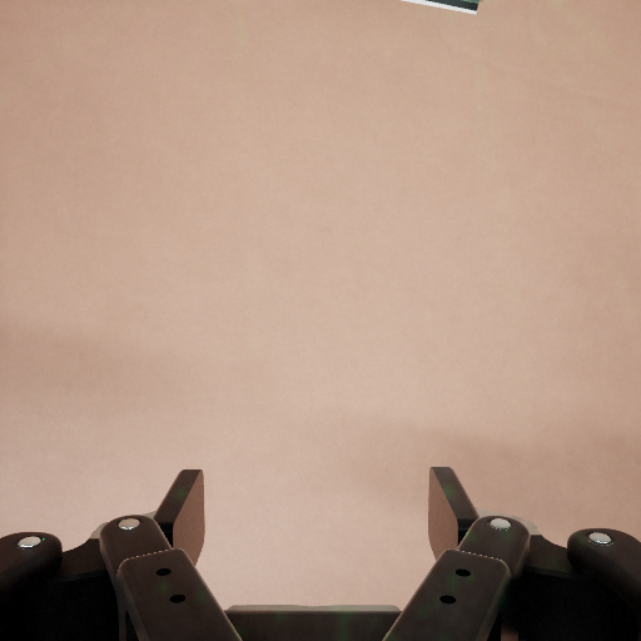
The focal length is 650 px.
How far to the side of the end effector does the spot at pixel [327, 43] lie?
Answer: 0.005 m to the right
right shift needed to reach the spot at pixel [619, 363]?
[1] No
[2] Yes
Answer: 2
distance gripper fingertips→the spot at pixel [526, 428]?
[1] 0.184 m
[2] 0.368 m
Answer: 1
if the hand moves 0.08 m straight ahead, does it still fall short of the spot at pixel [619, 363]
[1] No
[2] Yes
Answer: 2
Approach-axis distance from fingertips to the spot at pixel [327, 43], please.
[1] 0.036 m
[2] 0.067 m
[3] 0.230 m
[4] 0.124 m
Answer: 3
